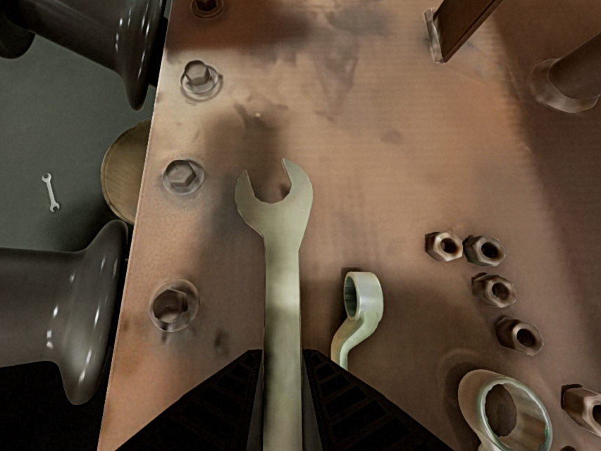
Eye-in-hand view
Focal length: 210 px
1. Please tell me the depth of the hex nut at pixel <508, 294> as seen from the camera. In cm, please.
11.5 cm.
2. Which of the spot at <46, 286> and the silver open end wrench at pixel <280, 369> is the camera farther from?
The spot at <46, 286> is deeper.
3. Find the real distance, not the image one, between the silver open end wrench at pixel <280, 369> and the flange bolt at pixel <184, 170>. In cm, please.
Roughly 10.8 cm.
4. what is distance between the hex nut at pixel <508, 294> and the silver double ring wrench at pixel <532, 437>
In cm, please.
I get 5.4 cm.
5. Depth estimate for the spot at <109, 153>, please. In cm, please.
Around 46.9 cm.
